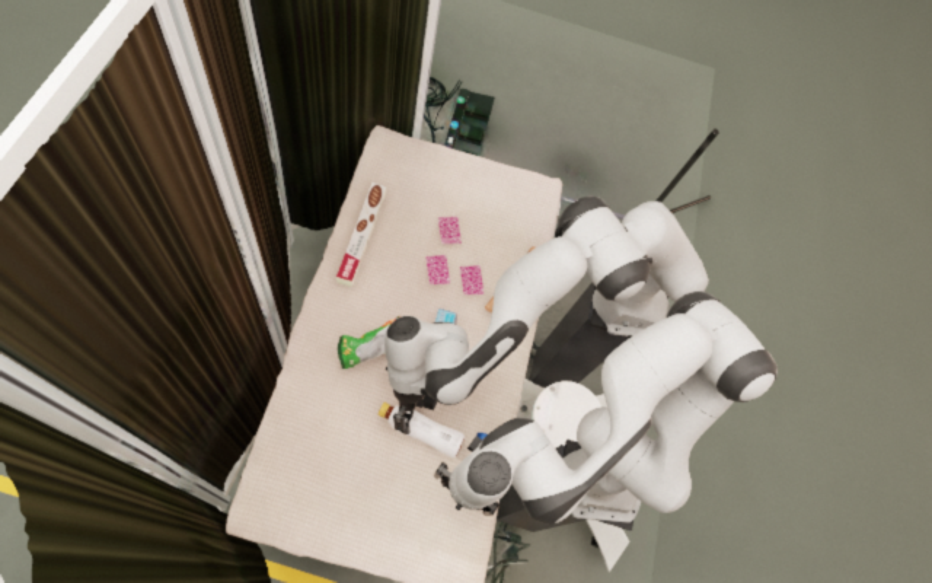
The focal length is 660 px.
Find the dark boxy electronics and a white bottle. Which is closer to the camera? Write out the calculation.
Dark boxy electronics: at (463, 115), depth ≈ 292.0 cm
White bottle: at (440, 435), depth ≈ 158.4 cm
Depths: 158.4 < 292.0
Answer: white bottle
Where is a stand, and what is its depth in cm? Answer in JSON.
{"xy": [715, 133], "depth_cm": 208.6}
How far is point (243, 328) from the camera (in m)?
1.613
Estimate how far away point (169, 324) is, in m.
1.186
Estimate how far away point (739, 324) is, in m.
1.127
